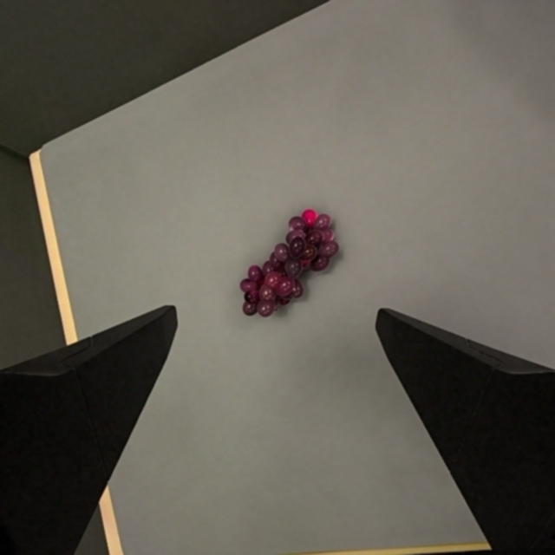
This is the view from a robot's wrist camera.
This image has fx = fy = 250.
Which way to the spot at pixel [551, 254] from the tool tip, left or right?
right

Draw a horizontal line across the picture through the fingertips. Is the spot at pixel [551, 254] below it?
No.

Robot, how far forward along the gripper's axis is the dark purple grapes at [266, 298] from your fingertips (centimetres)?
About 14.2 centimetres, forward only.

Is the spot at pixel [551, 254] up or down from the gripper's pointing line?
Shift down.

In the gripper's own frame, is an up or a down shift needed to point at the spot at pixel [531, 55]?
For pointing at the spot at pixel [531, 55], the required vertical shift in the gripper's frame is up.

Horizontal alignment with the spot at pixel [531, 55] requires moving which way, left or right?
Right, no doubt.

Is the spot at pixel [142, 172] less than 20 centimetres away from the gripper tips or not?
no

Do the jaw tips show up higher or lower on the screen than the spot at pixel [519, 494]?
In the picture, the jaw tips appear higher than the spot at pixel [519, 494].

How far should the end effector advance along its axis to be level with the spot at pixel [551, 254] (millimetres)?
Estimated 126 millimetres.

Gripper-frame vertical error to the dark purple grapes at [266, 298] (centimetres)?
Move 5.8 centimetres down.

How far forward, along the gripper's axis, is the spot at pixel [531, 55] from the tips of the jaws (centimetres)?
That'd be 20.8 centimetres.

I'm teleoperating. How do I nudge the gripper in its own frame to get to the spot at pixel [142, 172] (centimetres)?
Move the gripper 17.2 centimetres left, 6.8 centimetres up and 29.4 centimetres forward.

